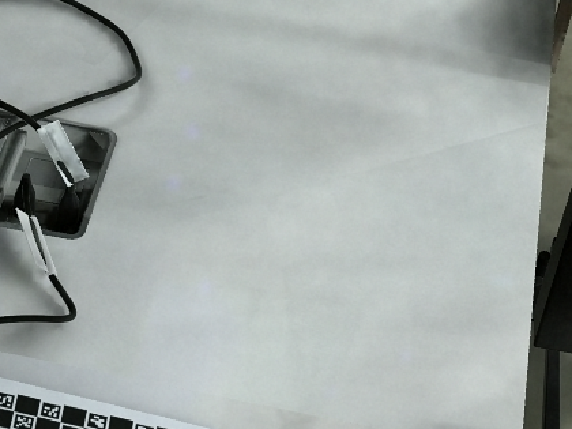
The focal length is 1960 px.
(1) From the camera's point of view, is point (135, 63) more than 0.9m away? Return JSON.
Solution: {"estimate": true}
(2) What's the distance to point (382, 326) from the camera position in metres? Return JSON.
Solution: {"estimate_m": 1.82}
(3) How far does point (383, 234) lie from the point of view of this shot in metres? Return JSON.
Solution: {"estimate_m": 1.92}
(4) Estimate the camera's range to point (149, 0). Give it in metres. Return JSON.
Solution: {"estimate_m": 2.16}
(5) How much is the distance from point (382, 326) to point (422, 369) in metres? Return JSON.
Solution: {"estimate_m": 0.06}
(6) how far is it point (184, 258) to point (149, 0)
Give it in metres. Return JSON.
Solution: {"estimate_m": 0.41}
